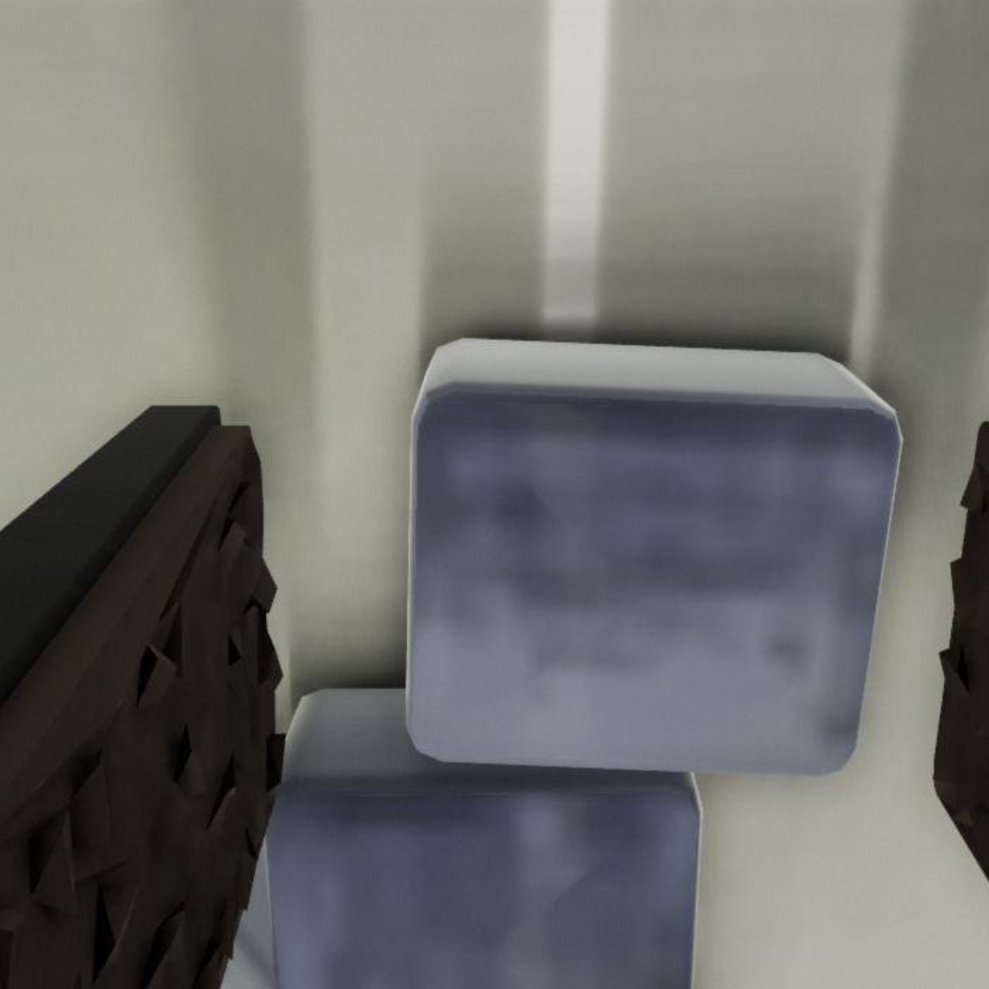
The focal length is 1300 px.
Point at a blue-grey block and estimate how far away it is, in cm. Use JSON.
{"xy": [754, 579], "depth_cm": 8.6}
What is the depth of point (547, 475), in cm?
8.3
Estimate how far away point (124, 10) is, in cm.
9.1
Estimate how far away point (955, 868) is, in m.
0.113
